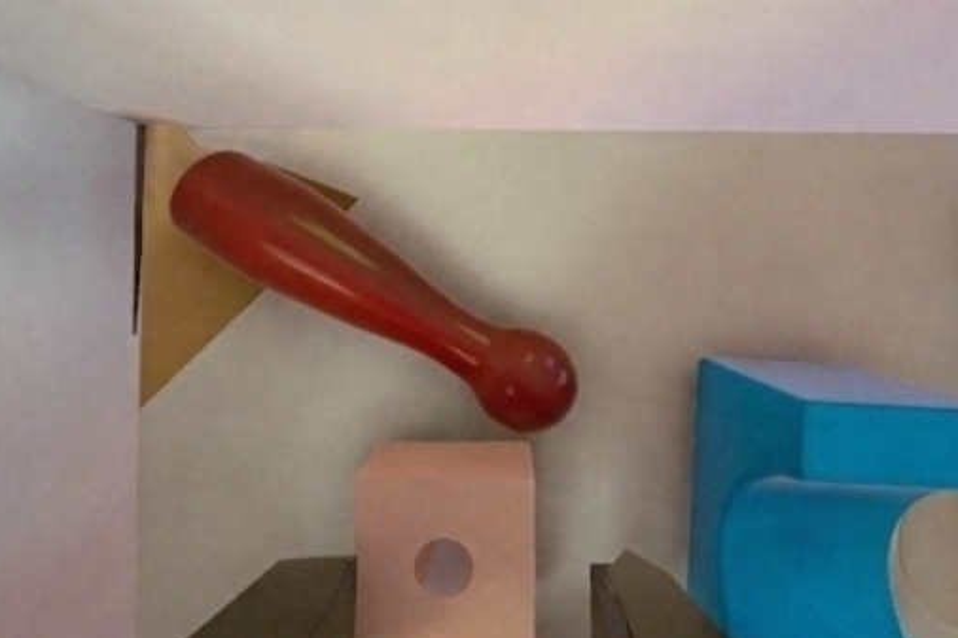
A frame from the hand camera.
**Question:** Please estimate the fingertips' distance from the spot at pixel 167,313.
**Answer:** approximately 7.8 cm

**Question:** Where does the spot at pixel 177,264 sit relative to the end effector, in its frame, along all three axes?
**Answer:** 6.0 cm to the left / 5.5 cm up / 1.5 cm forward

